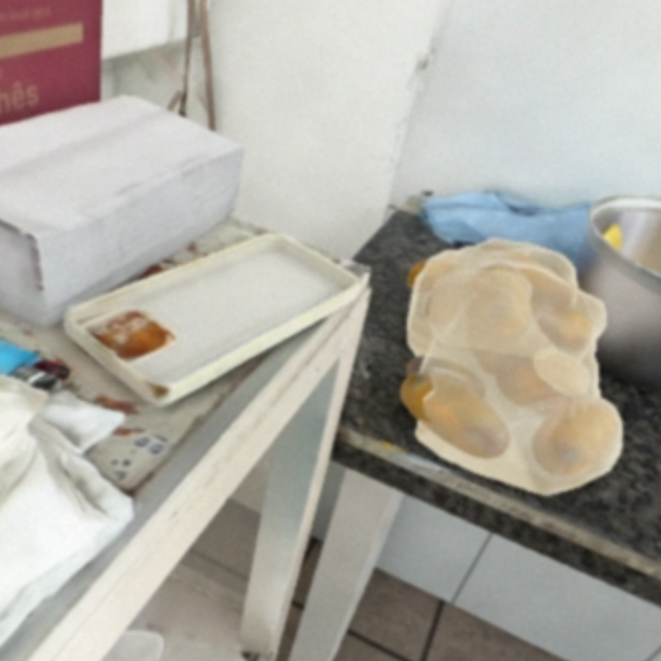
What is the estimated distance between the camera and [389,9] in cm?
93.5

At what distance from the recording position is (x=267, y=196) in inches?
45.22

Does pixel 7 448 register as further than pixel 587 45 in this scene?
No

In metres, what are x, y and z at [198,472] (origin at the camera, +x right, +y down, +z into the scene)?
(-0.061, 0.065, 0.285)

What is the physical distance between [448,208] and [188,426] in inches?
28.40

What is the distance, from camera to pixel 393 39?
95.0 centimetres

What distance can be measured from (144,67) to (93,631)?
42.89 inches

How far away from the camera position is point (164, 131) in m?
0.45

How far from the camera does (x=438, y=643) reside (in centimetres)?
139.7

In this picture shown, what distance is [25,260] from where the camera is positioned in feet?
1.05

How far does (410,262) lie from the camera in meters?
0.86

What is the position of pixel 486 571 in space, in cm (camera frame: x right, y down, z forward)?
(34.7, 53.8, 139.6)

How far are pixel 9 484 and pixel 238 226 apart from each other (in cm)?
29.0

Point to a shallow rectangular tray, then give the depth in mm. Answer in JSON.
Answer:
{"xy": [260, 295], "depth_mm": 405}

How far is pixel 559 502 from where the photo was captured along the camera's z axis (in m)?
0.55

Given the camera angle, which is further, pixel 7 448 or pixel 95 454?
pixel 95 454

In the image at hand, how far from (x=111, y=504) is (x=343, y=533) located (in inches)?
26.44
